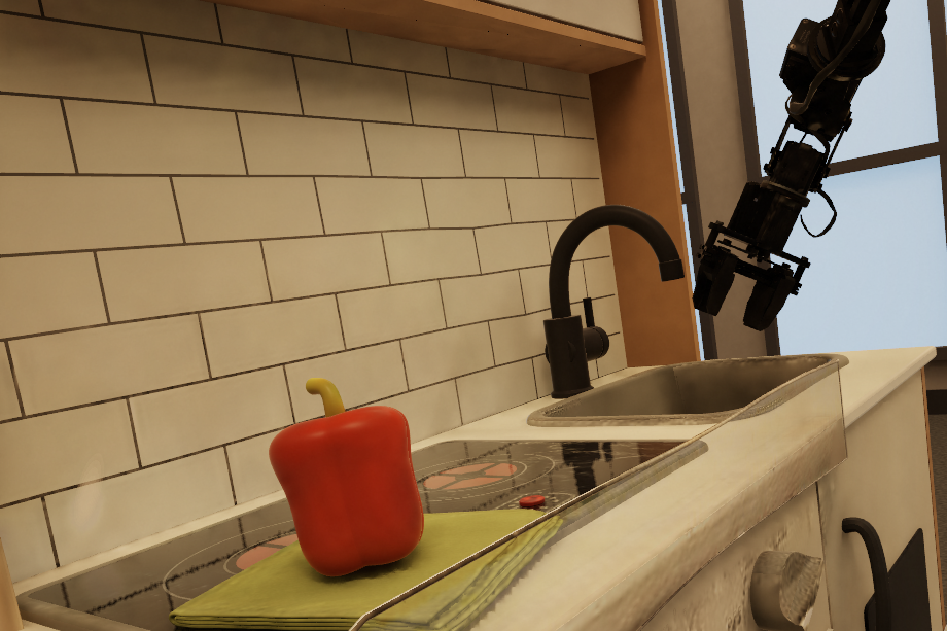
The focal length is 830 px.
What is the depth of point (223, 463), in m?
0.472
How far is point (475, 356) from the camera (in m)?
0.647
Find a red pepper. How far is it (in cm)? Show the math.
Position in the image: (345, 513)
Edge pixels: (321, 377), (371, 564)
Size in the image = √((371 − 321)² + (564 − 377)²) = 194 px
True size ≈ 6.9 cm
Distance from the camera = focal length × true size ÷ size in the image = 830 × 6.9 ÷ 194 = 29.5 cm
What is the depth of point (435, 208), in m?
0.618
